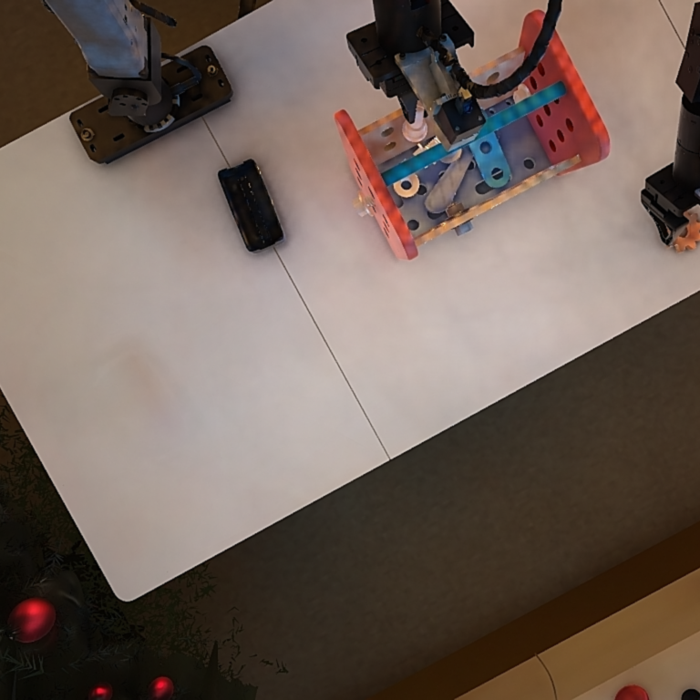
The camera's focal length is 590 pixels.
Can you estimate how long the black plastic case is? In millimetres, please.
113 mm
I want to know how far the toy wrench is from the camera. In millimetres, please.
751 mm
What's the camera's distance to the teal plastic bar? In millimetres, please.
745 mm
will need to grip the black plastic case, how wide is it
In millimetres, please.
54 mm
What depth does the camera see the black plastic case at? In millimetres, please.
768 mm
